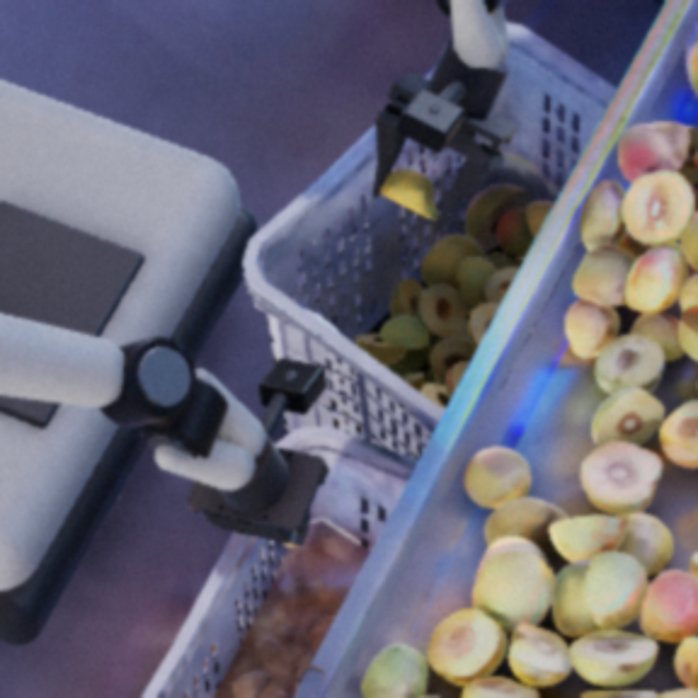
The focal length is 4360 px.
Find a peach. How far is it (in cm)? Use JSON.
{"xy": [611, 609], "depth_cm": 345.2}
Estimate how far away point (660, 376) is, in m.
3.584
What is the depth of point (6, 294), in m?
3.918
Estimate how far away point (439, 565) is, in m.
3.528
